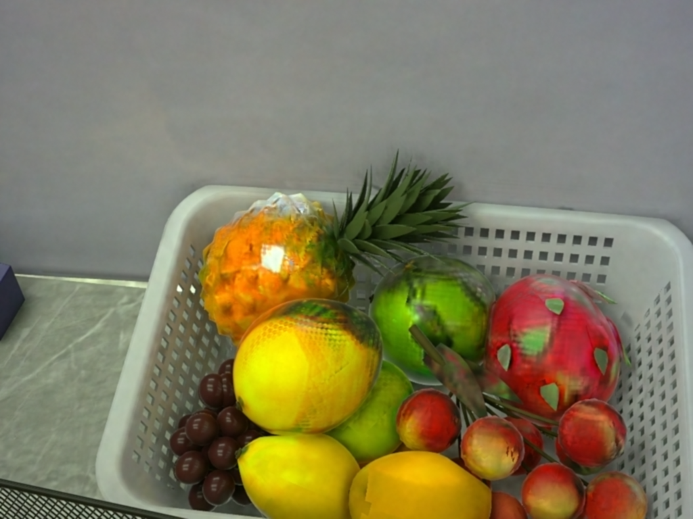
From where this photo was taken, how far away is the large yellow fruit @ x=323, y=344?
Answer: around 65.9 centimetres
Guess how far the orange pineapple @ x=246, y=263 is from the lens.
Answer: around 71.5 centimetres
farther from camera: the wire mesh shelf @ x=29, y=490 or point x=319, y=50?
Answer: point x=319, y=50
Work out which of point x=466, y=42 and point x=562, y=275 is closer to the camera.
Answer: point x=466, y=42
